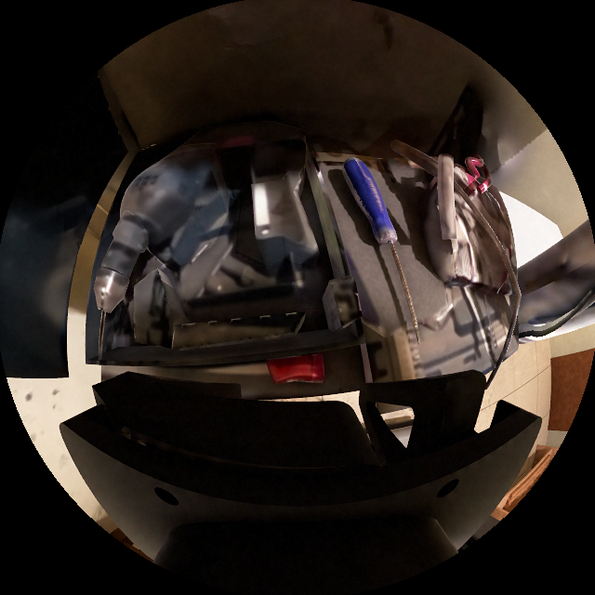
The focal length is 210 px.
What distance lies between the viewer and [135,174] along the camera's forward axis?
227 mm

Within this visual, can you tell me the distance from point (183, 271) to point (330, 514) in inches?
9.93

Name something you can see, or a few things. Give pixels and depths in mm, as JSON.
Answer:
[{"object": "bent pink handles", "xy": [473, 170], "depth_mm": 134}, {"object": "blue handled screwdriver", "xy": [369, 188], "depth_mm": 176}, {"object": "electric drill", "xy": [161, 221], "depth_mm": 159}, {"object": "small red block", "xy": [307, 369], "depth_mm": 166}, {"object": "thin bent rod", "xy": [484, 224], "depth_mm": 138}]

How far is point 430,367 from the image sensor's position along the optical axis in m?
0.154

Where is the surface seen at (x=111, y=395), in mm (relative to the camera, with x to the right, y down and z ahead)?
(-48, 25, 34)

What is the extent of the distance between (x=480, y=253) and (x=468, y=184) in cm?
7.9

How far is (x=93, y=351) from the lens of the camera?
14.3cm

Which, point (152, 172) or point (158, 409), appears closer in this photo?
point (158, 409)

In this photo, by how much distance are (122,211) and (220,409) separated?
229 millimetres

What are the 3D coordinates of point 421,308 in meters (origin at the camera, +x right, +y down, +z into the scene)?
(0.116, 0.010, 0.171)

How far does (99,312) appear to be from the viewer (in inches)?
6.42

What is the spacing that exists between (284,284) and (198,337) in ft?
0.332

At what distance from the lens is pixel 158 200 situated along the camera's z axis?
0.476 ft

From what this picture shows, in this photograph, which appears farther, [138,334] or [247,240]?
[247,240]

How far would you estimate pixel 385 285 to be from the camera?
0.177 metres

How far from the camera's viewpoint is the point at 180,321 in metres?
0.189

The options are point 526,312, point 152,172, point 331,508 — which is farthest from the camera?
point 526,312

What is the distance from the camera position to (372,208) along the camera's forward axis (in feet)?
0.572
